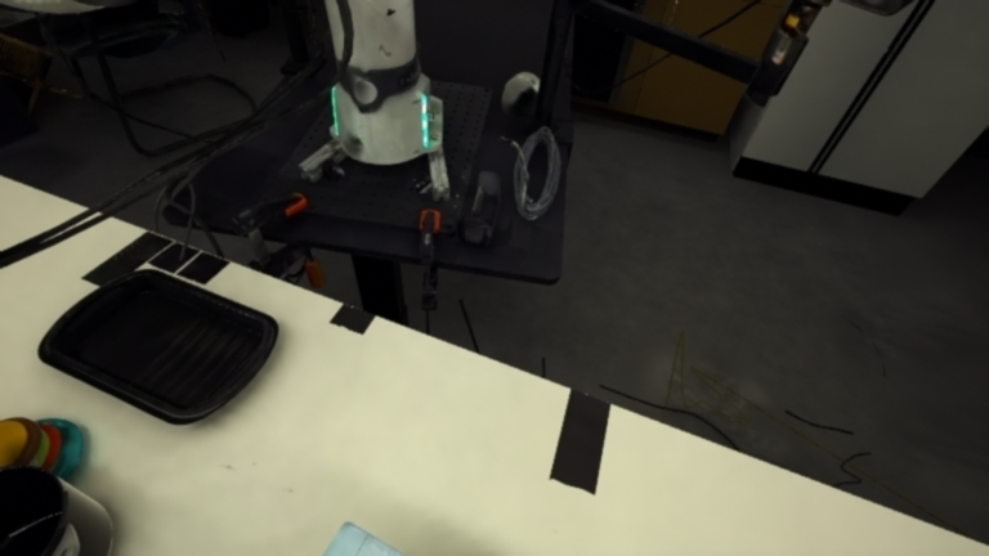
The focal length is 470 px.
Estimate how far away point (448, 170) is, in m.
0.796
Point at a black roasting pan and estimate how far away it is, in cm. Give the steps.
Position in the image: (186, 372)
Edge pixels: (128, 404), (187, 281)
Apparent size = √((187 - 128)² + (404 - 281)²) = 136 px
Actual size ≈ 16.6 cm
Distance from the camera = focal length × actual size / apparent size = 470 × 16.6 / 136 = 57.4 cm
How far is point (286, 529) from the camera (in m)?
0.452
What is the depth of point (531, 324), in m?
1.606
